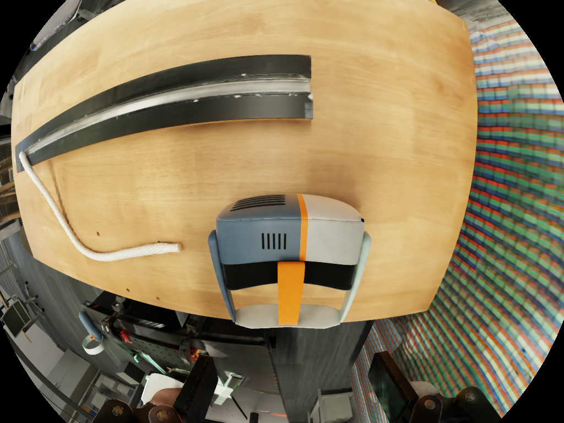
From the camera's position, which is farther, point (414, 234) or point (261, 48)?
point (414, 234)

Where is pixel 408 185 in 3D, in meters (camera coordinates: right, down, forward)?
(0.182, -0.037, 0.258)

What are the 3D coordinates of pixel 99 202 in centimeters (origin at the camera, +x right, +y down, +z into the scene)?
(-32.6, -1.5, 27.1)

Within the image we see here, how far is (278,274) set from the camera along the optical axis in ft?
0.61

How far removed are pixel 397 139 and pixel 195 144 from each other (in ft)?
0.88

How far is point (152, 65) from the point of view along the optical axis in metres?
0.20

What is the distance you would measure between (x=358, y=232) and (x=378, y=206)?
0.323 feet

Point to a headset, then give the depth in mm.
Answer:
(285, 240), 188 mm

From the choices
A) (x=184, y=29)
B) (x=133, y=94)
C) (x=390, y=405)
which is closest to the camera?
(x=390, y=405)

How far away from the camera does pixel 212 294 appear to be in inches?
12.65

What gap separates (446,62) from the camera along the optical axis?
192mm

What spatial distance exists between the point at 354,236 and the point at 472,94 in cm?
33.4

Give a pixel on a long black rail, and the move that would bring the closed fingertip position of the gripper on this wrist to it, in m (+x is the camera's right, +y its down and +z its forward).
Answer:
[164, 96], offset (-0.137, -0.210, 0.084)

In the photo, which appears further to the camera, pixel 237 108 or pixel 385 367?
pixel 237 108

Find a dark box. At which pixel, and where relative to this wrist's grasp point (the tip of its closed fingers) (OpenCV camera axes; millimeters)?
(130, 370), offset (-527, 467, 331)

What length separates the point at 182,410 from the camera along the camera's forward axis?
46 millimetres

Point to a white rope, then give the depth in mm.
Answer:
[132,251], 282 mm

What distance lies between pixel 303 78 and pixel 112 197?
337 millimetres

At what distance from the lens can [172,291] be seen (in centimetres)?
32.3

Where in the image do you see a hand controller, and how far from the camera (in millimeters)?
(95, 332), 383 millimeters

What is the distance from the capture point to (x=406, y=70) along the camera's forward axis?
8.10 inches

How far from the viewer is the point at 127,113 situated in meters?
0.18
